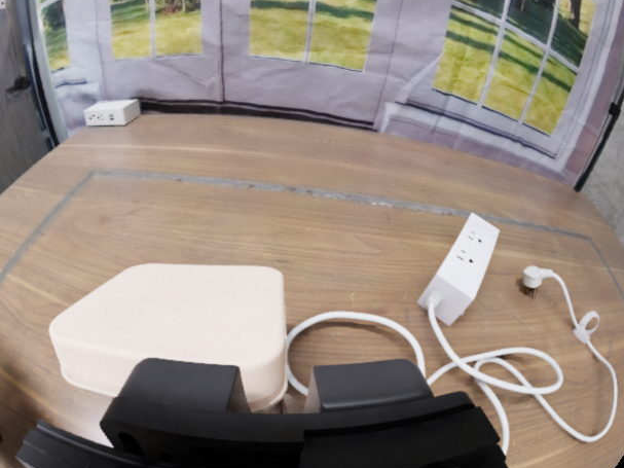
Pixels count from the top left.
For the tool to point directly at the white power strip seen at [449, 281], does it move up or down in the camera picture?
up
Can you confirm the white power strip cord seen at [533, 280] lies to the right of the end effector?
yes
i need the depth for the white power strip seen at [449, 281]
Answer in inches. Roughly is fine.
9 inches
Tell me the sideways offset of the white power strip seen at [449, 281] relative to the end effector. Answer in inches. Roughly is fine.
right: 6 inches
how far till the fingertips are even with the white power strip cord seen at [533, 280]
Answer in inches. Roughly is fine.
5 inches
